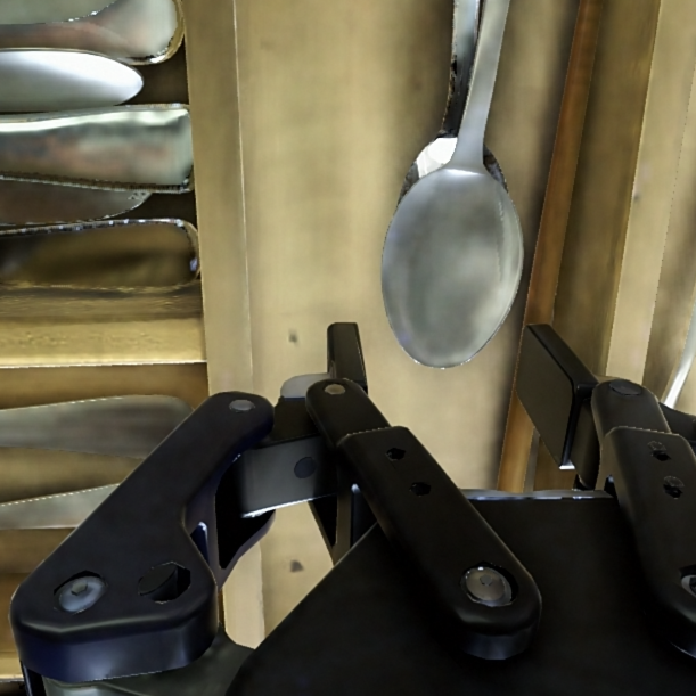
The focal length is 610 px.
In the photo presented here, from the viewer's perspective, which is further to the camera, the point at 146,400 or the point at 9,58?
the point at 146,400

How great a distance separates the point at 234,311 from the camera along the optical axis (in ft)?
0.464

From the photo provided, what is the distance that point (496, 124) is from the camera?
0.537 feet

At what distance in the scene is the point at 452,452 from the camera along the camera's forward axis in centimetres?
19.5

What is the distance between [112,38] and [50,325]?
0.227 ft

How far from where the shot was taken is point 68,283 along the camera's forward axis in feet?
0.537

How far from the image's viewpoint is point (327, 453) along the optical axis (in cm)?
12.1

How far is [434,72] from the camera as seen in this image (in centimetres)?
15.8

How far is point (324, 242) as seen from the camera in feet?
0.559

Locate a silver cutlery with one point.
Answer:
(150, 133)

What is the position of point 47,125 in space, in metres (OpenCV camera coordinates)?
(-0.074, -0.055, 0.148)

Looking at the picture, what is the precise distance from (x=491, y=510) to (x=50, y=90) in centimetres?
13.9

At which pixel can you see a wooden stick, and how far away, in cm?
(550, 211), 16.4 cm

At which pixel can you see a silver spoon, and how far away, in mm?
(443,250), 158 mm

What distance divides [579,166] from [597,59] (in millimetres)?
26

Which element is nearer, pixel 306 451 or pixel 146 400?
pixel 306 451

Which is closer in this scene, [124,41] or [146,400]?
[124,41]

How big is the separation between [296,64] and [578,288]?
3.73 inches

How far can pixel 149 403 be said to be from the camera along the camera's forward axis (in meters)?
0.179

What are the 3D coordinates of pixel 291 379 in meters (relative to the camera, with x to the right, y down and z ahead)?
(-0.013, 0.007, 0.138)
